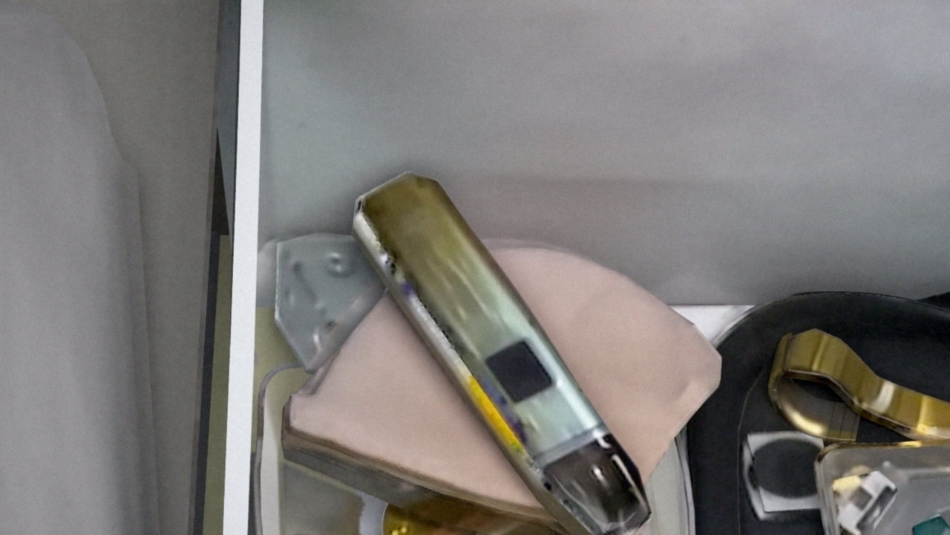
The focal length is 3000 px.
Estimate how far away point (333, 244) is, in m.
0.82
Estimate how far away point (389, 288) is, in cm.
79.0
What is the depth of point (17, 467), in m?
0.49
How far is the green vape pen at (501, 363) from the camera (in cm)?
77.1
